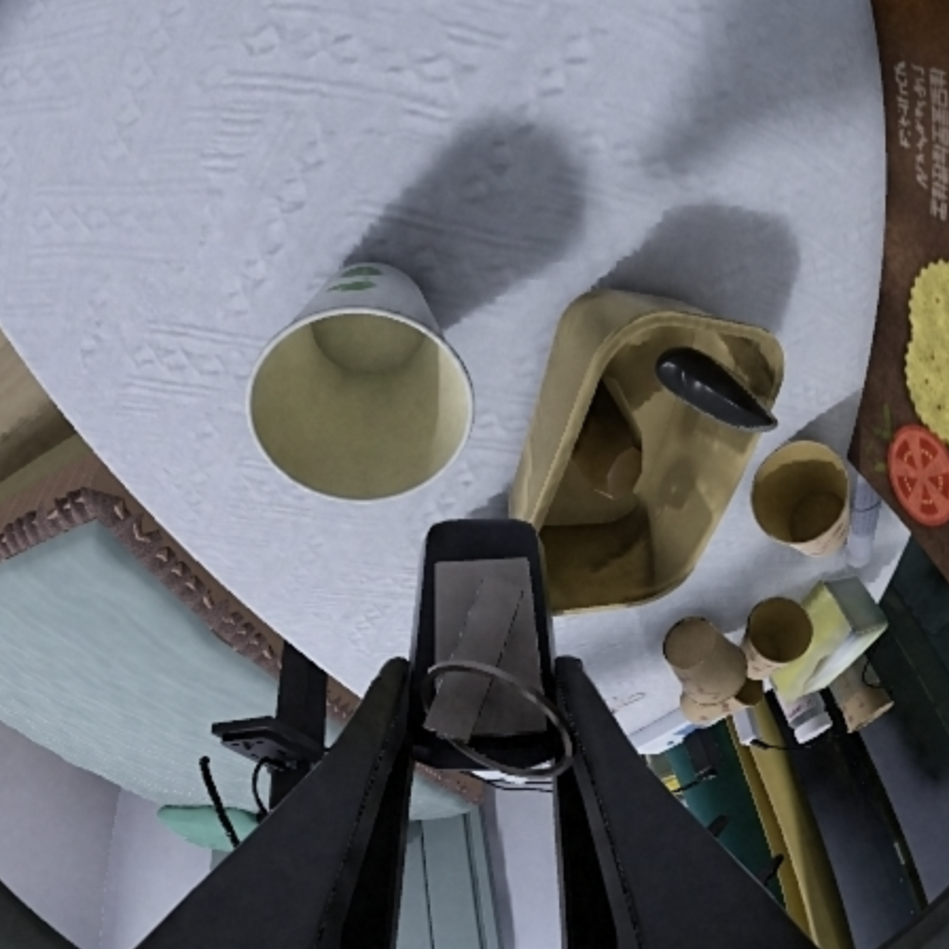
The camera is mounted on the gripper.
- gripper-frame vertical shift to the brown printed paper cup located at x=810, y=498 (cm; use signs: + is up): -10.4
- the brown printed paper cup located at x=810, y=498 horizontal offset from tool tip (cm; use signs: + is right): +26.4
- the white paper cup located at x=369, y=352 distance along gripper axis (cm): 15.1
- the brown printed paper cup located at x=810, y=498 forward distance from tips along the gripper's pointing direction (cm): 21.3
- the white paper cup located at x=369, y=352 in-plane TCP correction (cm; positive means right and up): -4.9, +1.7
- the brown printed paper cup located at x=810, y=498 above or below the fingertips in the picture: above
